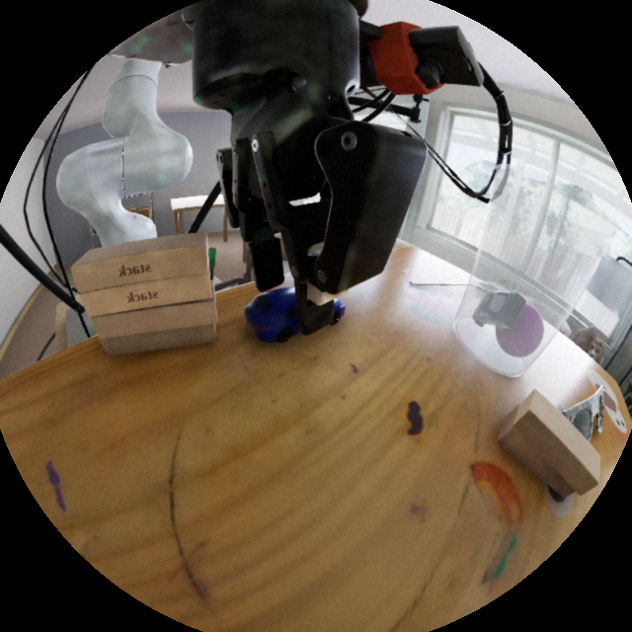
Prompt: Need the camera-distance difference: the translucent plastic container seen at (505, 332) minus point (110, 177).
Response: Approximately -78 mm.

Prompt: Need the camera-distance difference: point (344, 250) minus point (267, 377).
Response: Approximately -47 mm.

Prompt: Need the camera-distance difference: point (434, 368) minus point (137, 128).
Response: Approximately -66 mm.

